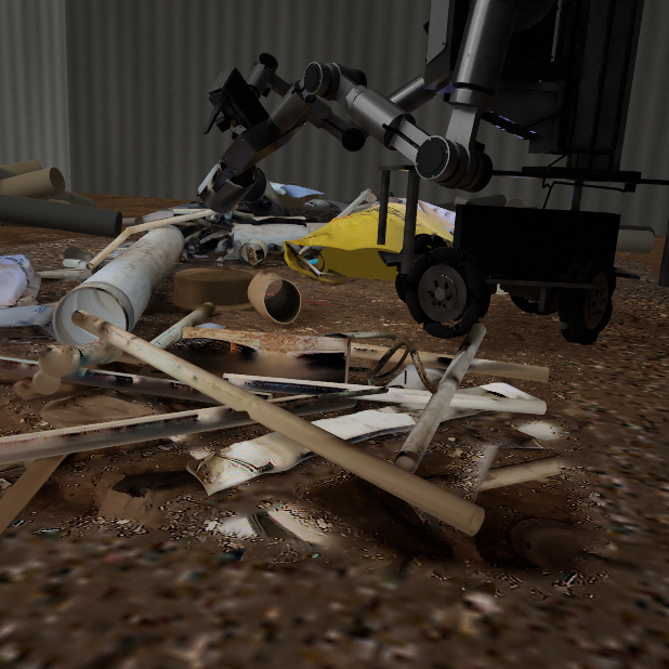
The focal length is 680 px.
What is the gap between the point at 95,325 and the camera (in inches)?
39.50

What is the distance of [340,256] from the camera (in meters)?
2.07

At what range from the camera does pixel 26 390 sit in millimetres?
917

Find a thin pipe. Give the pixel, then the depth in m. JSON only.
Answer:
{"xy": [132, 427], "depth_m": 0.741}

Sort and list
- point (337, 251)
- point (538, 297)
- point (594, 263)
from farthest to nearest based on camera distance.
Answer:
point (337, 251), point (538, 297), point (594, 263)

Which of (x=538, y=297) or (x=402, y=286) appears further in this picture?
(x=402, y=286)

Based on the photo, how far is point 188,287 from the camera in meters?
1.50

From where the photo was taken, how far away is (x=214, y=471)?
0.71 meters

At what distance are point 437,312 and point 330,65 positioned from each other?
1.587 feet

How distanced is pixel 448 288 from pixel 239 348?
480mm

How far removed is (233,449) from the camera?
2.470 ft

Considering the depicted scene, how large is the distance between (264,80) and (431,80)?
16.75 inches

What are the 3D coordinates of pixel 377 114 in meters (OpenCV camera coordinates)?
(0.064, -0.331, 1.022)

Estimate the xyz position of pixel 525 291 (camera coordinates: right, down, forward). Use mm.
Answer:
(388, -87, 1380)

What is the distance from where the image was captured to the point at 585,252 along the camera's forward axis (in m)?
1.39

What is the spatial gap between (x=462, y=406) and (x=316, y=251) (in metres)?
1.22

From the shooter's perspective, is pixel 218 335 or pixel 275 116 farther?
pixel 275 116

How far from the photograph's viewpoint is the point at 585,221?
137.6cm

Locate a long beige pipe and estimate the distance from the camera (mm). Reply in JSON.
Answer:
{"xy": [409, 484], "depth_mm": 640}
